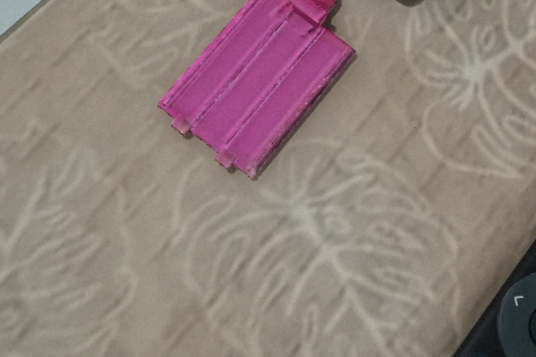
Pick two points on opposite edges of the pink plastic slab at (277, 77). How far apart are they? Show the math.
True span: about 3.7 cm
Edges: (221, 30), (311, 105)
Apparent span = sqrt((311 - 221)^2 + (105 - 30)^2) = 117 px
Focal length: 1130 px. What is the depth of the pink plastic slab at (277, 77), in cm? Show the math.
Distance from the camera = focal length * true span / apparent span = 1130 * 3.7 / 117 = 35.7 cm
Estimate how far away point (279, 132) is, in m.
0.348
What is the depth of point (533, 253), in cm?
33.9
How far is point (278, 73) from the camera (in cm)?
35.5
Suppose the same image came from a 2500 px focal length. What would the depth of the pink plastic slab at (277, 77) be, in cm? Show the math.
Distance from the camera = focal length * true span / apparent span = 2500 * 3.7 / 117 = 79.1 cm
